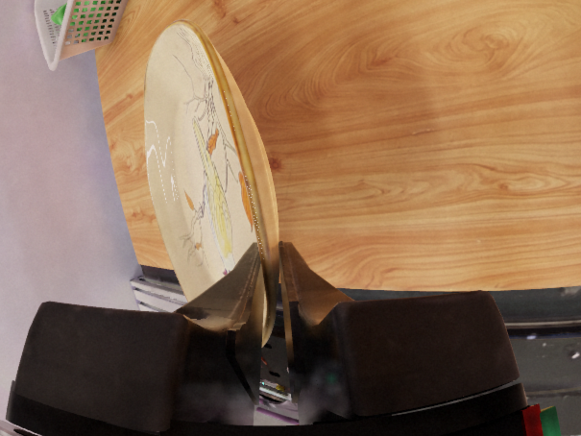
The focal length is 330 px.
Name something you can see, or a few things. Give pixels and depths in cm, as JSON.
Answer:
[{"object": "cream plate", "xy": [188, 133], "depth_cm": 20.6}]

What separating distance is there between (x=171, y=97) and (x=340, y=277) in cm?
19.8

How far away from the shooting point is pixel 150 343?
2.9 cm

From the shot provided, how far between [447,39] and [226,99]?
157mm

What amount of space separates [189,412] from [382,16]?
0.238 m

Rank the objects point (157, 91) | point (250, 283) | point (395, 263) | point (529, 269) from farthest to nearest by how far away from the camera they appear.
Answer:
point (395, 263) > point (157, 91) > point (529, 269) > point (250, 283)

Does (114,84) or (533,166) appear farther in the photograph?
(114,84)

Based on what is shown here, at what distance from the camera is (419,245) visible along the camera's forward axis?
22.6 centimetres

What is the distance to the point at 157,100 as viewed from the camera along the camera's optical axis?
22.1 centimetres

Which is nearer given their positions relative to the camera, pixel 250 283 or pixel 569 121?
pixel 250 283

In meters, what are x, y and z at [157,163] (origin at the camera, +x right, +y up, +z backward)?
(-0.115, 0.046, -0.261)

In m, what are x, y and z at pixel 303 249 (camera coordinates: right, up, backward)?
(0.012, -0.028, -0.291)

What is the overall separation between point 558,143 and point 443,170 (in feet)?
0.268

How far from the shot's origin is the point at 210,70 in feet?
0.485

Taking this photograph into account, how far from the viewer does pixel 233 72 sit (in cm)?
28.0

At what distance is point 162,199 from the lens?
0.269 m

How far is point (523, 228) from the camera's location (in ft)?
0.579

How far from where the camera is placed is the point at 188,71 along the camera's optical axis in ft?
0.576
